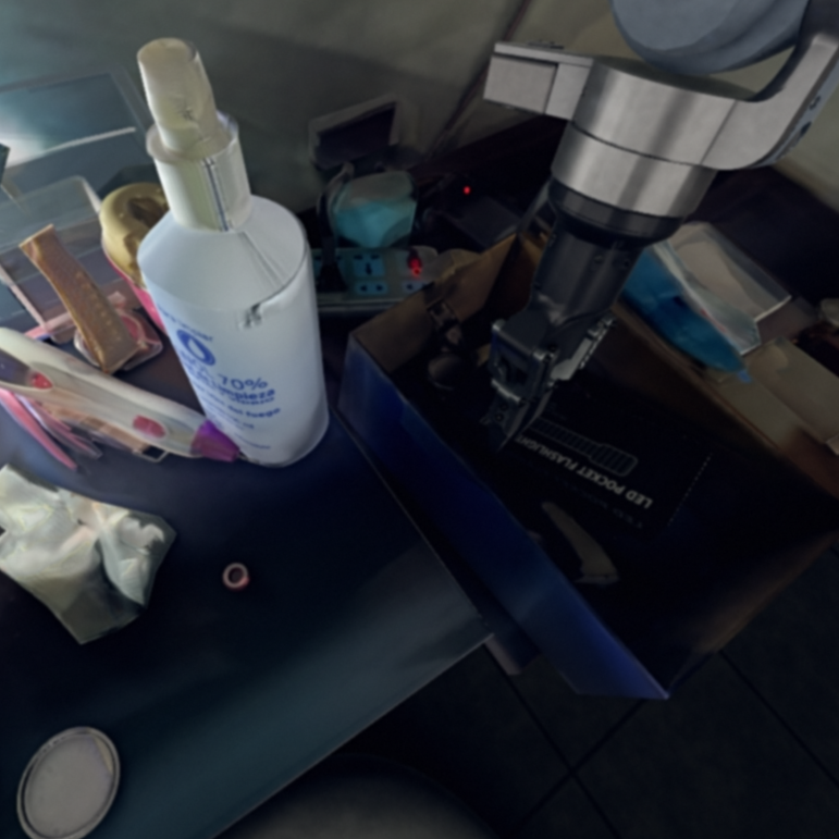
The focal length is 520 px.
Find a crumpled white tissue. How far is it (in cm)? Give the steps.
Pixel: (41, 551)
Edge pixels: (3, 533), (150, 592)
Size in the image = √((150 − 3)² + (592 − 533)²) = 158 px
Actual size ≈ 8.5 cm
Depth = focal length × actual size / size in the image = 520 × 8.5 / 158 = 28.0 cm
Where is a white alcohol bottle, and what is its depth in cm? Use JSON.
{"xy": [246, 278], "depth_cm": 20.0}
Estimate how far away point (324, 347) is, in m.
0.546
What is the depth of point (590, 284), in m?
0.281
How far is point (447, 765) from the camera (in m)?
0.742
